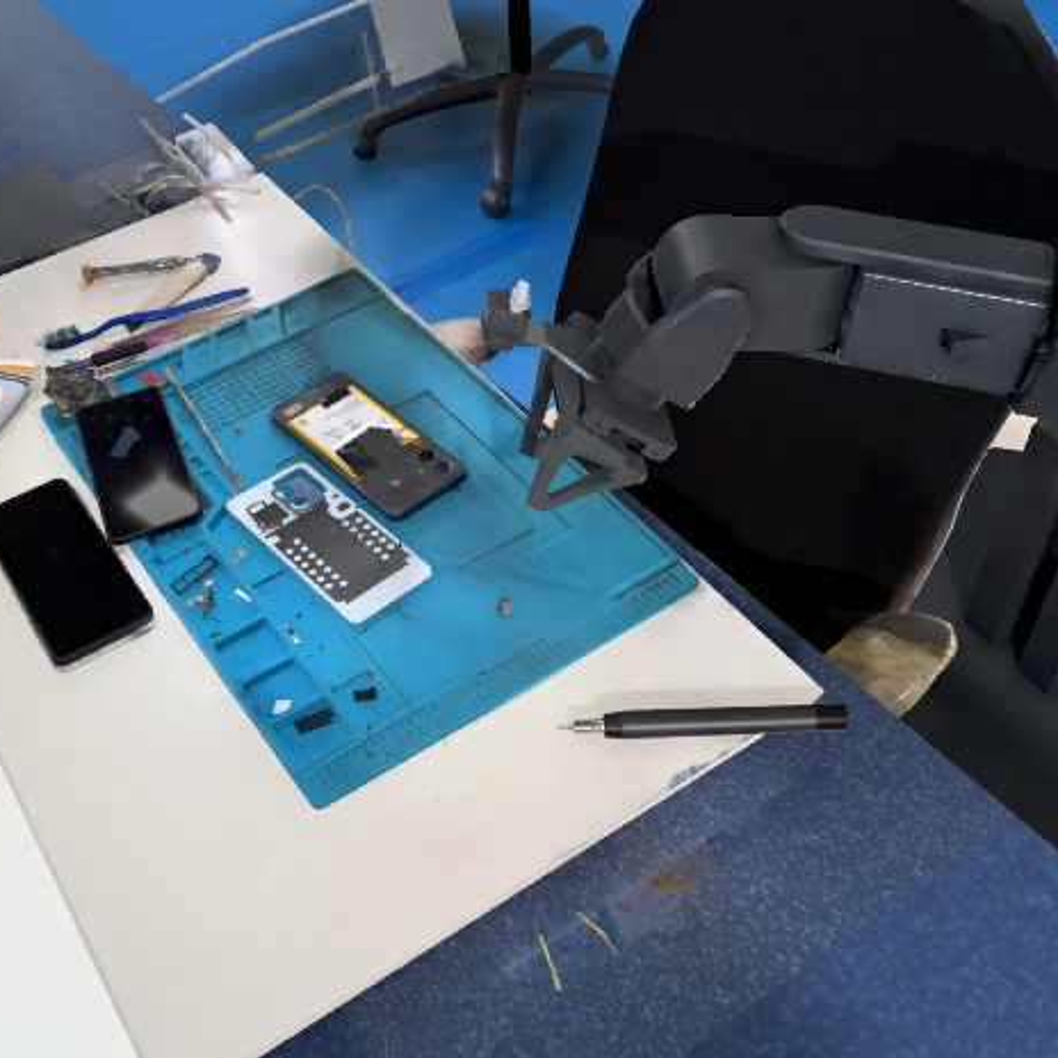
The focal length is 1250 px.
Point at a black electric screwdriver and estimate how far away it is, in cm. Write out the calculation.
Location: (810, 719)
Opposite edges: (559, 726), (848, 717)
Apparent size = √((848 - 559)² + (726 - 717)²) = 289 px
Actual size ≈ 17.4 cm
Distance = focal length · actual size / apparent size = 1250 · 17.4 / 289 = 75.3 cm
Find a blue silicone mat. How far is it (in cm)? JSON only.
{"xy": [564, 575], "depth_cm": 86.8}
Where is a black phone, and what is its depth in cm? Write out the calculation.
Location: (142, 427)
Opposite edges: (91, 479), (182, 451)
Apparent size = √((182 - 91)² + (479 - 451)²) = 95 px
Actual size ≈ 7.1 cm
Distance = focal length · actual size / apparent size = 1250 · 7.1 / 95 = 93.4 cm
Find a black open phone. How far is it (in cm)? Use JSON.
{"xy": [395, 477], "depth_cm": 93.4}
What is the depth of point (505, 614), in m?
0.844
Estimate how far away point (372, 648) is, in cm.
83.7
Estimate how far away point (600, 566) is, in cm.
87.1
